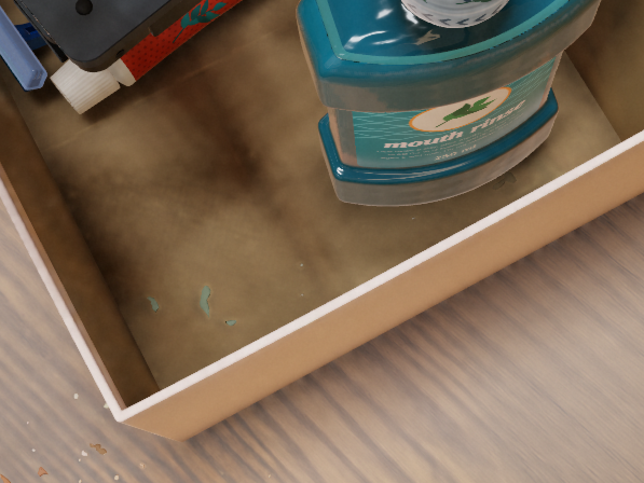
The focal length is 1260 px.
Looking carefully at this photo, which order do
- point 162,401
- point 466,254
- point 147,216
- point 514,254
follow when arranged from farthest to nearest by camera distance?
point 147,216 > point 514,254 > point 466,254 > point 162,401

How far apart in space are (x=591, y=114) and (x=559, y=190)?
4.42 inches

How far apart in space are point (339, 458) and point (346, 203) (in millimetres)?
86

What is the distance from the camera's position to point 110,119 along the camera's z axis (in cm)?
44.0

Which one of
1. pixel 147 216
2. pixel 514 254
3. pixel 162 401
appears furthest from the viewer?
pixel 147 216

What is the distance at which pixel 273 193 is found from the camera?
431 millimetres

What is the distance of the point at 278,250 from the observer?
0.426 metres

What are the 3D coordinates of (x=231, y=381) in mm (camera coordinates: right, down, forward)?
(-25, 38, 345)

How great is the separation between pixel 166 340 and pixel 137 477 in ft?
0.151

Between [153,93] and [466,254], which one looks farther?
[153,93]

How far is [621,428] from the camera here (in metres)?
0.409

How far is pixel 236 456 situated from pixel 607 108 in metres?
0.171

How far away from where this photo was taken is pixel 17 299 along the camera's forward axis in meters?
0.430

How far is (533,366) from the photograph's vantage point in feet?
1.363

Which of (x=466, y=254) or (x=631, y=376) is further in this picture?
(x=631, y=376)

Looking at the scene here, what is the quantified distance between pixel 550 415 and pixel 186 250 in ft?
0.439

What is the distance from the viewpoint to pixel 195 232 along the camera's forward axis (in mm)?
429

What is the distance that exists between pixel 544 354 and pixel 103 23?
0.198 meters

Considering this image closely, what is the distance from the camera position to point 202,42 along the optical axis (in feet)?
1.460

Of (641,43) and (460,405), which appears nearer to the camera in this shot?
(641,43)

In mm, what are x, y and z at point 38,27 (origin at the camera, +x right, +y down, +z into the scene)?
(-70, -53, 310)

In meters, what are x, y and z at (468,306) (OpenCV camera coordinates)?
(0.049, 0.022, 0.421)

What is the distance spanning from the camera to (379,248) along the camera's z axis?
42.5 centimetres
